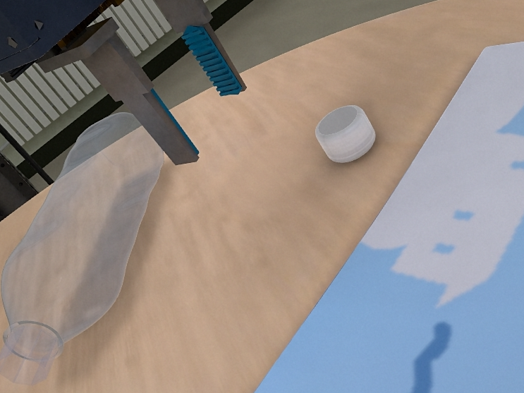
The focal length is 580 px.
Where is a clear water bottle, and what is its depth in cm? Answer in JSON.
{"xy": [60, 243], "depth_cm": 34.0}
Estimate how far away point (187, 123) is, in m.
0.541
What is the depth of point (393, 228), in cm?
28.5
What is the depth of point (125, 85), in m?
0.299
